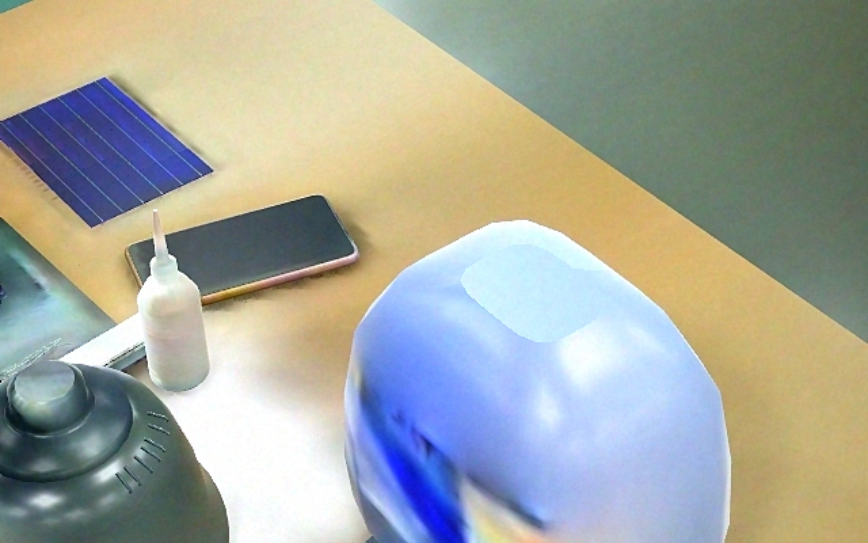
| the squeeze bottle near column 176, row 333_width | 0.04m |
